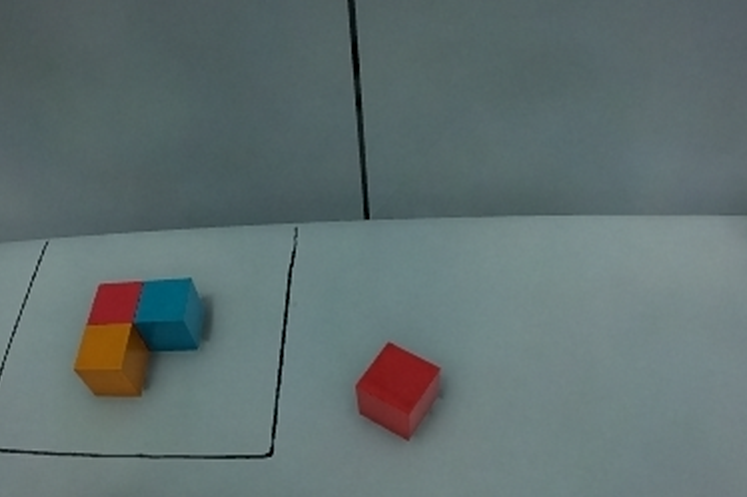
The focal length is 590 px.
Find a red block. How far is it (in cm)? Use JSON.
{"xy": [388, 380], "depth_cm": 36.9}
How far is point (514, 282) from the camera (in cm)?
46.3
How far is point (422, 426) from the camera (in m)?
0.390
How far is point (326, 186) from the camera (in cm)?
48.5
